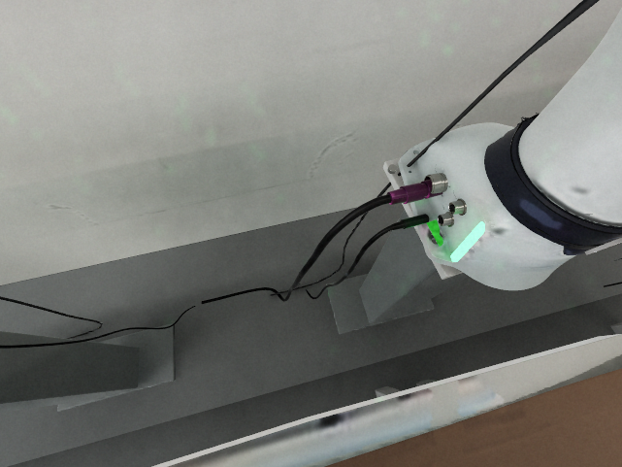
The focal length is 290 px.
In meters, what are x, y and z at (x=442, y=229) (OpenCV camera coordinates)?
(0.162, -0.012, 0.350)

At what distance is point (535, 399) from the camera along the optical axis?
0.206 metres

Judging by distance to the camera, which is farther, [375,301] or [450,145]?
[375,301]

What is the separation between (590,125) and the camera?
0.556 feet

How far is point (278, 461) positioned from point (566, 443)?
18.2cm

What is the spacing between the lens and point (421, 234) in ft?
1.169

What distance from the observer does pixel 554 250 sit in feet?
0.840

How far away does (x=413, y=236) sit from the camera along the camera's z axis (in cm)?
45.2

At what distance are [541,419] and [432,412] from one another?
0.070 metres

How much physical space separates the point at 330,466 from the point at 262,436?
46 millimetres

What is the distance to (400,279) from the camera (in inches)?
22.08

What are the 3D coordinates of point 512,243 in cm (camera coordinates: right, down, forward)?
(18.9, 0.3, 27.0)

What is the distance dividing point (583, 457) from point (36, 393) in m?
0.781

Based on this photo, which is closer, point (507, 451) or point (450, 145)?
point (507, 451)

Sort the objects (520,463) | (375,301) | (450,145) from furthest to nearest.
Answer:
1. (375,301)
2. (450,145)
3. (520,463)

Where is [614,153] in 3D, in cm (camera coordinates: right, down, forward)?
(18.1, -5.1, 16.6)

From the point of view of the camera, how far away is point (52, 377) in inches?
23.98

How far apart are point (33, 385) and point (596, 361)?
2.654ft

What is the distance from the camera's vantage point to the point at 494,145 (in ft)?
0.876

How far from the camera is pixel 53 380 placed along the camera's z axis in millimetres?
610

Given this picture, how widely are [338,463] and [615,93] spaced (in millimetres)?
268

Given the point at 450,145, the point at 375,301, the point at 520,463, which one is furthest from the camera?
the point at 375,301
